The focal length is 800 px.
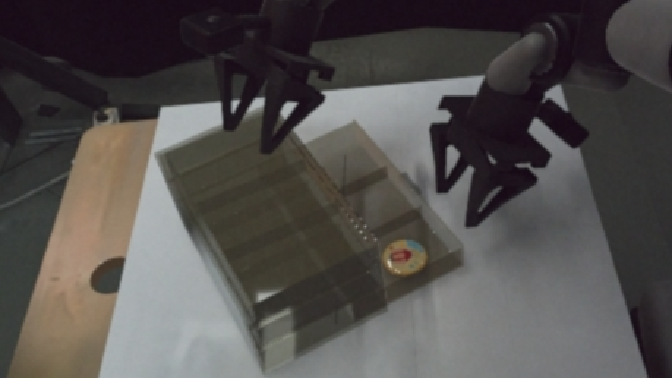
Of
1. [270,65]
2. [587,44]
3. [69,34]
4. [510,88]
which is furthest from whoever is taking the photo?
[69,34]

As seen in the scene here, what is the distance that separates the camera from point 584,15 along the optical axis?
1.990 ft

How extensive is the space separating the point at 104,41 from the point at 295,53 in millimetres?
1360

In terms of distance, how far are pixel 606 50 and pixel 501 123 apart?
5.26 inches

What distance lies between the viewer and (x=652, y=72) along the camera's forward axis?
1.649 ft

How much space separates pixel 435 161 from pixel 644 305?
586 mm

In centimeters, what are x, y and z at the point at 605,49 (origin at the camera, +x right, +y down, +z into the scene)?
(20.1, -10.4, 59.3)

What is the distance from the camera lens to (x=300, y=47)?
2.453 feet

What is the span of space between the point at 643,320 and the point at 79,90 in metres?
1.30

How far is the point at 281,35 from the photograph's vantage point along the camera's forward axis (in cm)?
73.7

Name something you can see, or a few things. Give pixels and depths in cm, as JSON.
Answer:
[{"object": "round yellow badge", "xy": [401, 255], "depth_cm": 79.3}, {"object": "clear storage box", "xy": [302, 290], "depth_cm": 68.2}]

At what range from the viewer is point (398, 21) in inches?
79.36

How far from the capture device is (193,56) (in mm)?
2059

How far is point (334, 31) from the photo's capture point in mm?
2030

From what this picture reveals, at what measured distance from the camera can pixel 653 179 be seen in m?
1.59

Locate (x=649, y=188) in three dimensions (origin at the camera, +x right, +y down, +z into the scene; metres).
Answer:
(0.622, -0.001, 1.580)

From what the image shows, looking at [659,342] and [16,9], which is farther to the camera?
[16,9]

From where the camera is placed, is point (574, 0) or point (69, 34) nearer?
point (574, 0)
